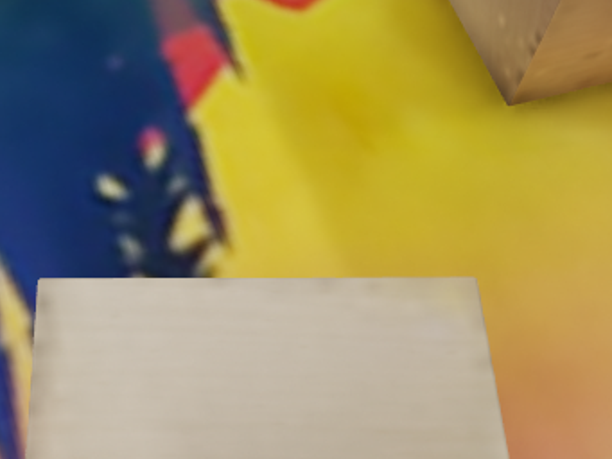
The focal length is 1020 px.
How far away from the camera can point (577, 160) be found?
228mm

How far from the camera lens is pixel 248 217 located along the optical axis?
0.212 meters

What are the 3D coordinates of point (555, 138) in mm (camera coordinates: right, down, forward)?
(53, -20, 230)

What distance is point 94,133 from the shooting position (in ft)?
0.714

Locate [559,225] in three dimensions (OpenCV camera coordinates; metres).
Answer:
(0.051, -0.001, 0.220)

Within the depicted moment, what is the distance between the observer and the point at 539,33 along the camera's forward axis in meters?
0.211

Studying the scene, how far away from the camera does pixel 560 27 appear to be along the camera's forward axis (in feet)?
0.688

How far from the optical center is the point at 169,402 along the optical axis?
0.130 metres

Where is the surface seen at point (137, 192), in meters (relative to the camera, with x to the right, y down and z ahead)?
(-0.036, -0.008, 0.212)

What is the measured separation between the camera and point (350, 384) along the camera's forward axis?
0.440 feet

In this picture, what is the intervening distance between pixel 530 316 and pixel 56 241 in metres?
0.096

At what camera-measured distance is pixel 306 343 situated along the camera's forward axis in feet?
0.446

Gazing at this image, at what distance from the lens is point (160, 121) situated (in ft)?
0.725

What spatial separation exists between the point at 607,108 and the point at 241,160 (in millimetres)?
83
